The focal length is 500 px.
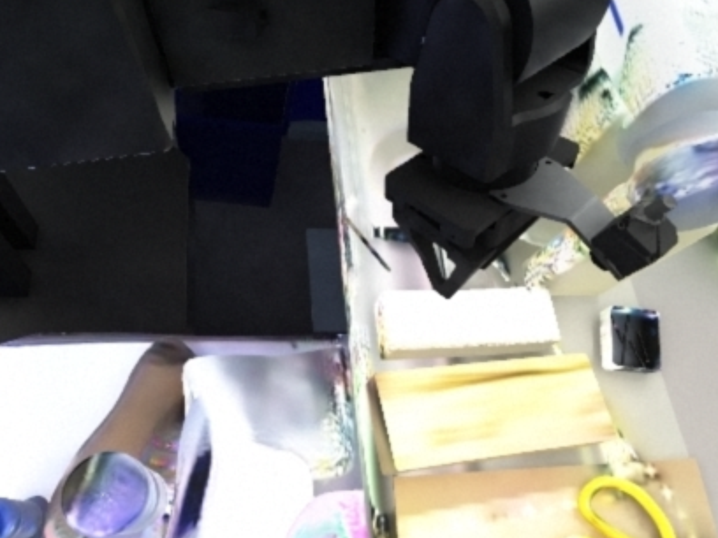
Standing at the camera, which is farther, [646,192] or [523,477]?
[523,477]

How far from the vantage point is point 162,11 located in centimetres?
22.6

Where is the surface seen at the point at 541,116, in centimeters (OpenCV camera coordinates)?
(8.3, -6.8, 24.1)

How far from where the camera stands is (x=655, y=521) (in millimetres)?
386

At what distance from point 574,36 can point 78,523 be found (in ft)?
1.507

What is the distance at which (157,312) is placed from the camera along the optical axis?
87.4 cm

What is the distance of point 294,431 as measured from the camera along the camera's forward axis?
468 mm

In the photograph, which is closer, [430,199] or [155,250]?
[430,199]

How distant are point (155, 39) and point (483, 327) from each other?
0.303 m

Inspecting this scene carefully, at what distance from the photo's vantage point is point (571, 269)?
0.422 m

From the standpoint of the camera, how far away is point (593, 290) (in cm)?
46.9

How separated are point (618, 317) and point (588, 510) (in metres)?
0.187

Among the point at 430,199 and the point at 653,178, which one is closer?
the point at 430,199

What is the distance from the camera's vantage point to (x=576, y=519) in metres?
0.379

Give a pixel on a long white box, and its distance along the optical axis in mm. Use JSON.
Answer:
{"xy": [481, 322], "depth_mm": 413}

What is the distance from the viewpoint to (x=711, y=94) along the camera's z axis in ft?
1.085

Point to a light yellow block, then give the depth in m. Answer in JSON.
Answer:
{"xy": [447, 405], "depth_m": 0.367}

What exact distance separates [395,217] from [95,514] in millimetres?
333

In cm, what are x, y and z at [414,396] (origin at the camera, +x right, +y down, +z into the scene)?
(4.0, 9.6, 36.4)
